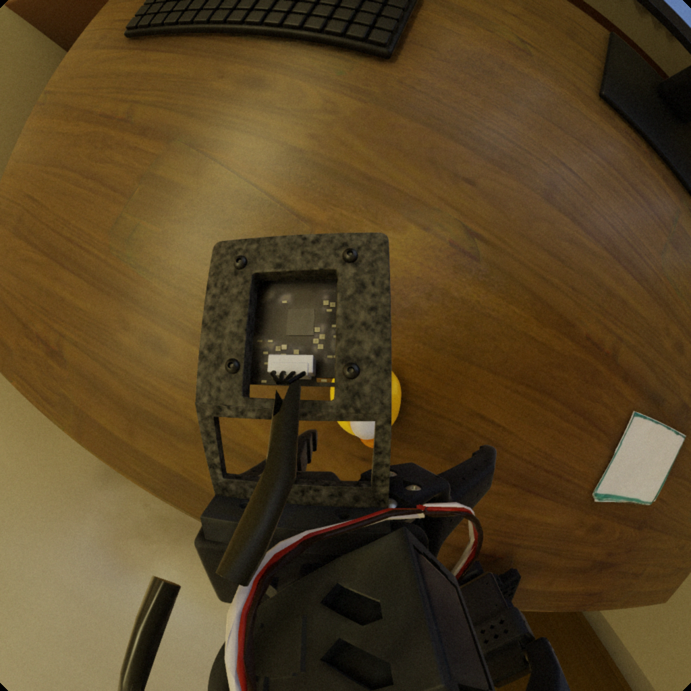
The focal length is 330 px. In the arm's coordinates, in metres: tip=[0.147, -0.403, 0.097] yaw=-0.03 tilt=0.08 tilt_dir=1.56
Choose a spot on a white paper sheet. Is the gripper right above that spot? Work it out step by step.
White paper sheet: at (648, 444)
Where the gripper would land: (343, 403)
Gap right in the image ≈ 0.347 m
Gap up in the image ≈ -0.077 m
Image right, in the arm's axes = (cos(yaw), sin(yaw)) = (cos(-0.03), sin(-0.03)) = (1.000, -0.030)
Image up, in the arm's axes = (-sin(yaw), cos(yaw)) = (0.030, 1.000)
Move = gap right × image right + gap up × image up = 0.347 × (1.000, -0.030) + (-0.077) × (0.030, 1.000) = (0.345, -0.087) m
New position = tip + move = (0.147, -0.403) + (0.345, -0.087) = (0.492, -0.490) m
Distance to move = √(0.345² + (-0.087)²) = 0.356 m
Lined up (within 0.02 m)? 0.356 ≥ 0.02, so no
